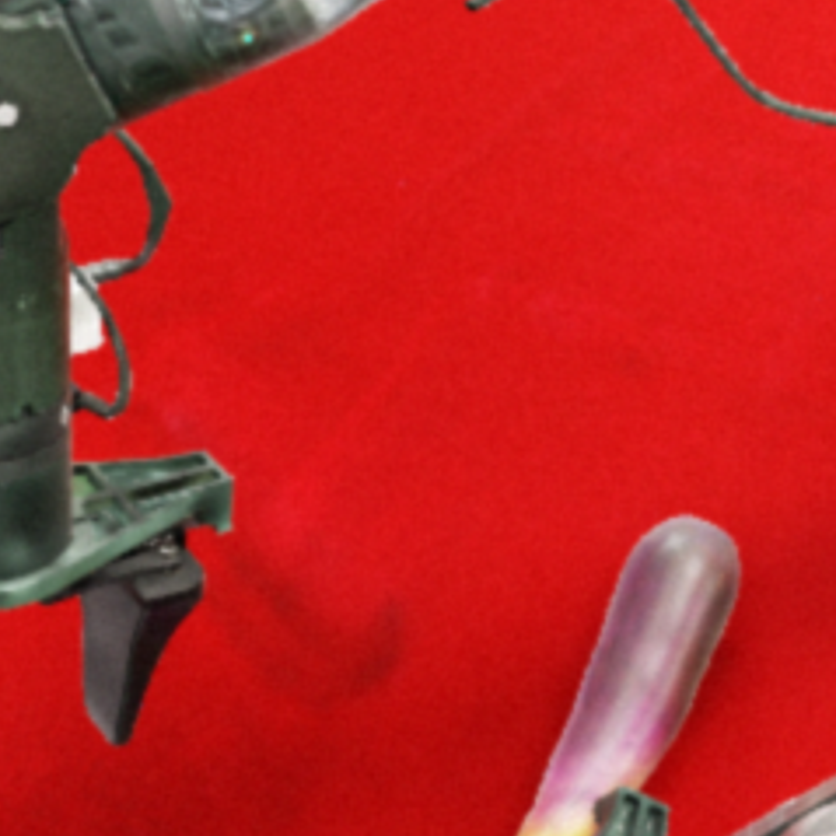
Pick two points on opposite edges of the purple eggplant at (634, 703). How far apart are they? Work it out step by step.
Physical span: about 4.0 cm
Opposite edges: (581, 683), (682, 722)
Apparent span = sqrt((682 - 581)^2 + (722 - 683)^2) = 108 px
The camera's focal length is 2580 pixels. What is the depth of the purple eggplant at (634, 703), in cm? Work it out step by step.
Distance from the camera = focal length * physical span / apparent span = 2580 * 4.0 / 108 = 95.6 cm
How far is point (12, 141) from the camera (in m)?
0.666
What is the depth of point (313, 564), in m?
0.999
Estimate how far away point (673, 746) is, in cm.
97.2
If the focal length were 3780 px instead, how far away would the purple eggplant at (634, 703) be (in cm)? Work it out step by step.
Distance from the camera = focal length * physical span / apparent span = 3780 * 4.0 / 108 = 140.0 cm
